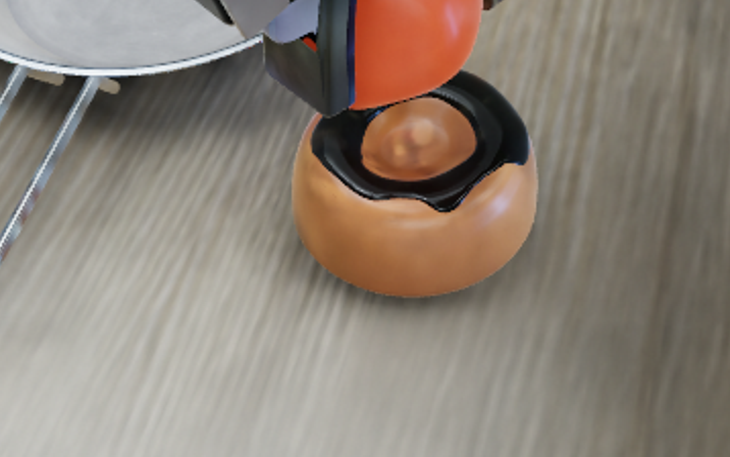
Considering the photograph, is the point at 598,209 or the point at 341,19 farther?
the point at 598,209

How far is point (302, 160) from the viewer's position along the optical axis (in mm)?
296

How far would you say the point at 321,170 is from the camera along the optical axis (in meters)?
0.290

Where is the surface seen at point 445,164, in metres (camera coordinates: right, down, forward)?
(0.019, -0.015, 0.295)

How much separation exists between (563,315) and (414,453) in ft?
0.169

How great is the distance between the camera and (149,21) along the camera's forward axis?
35.8 cm

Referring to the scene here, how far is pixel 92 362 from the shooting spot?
0.950 feet

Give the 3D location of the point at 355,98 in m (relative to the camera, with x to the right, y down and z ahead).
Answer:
(-0.002, -0.027, 0.260)

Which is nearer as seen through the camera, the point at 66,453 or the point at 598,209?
the point at 66,453

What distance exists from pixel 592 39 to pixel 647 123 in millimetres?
35

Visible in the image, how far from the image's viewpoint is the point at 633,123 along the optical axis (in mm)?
334

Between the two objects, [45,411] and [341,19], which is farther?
[45,411]

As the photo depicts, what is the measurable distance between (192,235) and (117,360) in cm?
3.9

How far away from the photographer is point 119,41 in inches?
13.91

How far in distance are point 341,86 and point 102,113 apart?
11.0cm

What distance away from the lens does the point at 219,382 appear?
0.286m

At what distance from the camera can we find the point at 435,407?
282mm

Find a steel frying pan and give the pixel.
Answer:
(37, 7)
